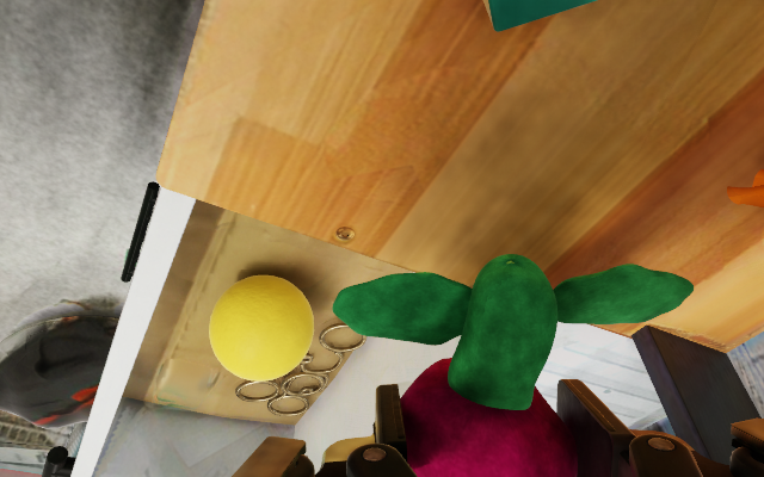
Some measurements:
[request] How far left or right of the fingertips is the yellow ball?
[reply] Left 0.092 metres
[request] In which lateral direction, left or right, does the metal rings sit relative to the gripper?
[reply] Left
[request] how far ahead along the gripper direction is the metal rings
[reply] 0.236 metres
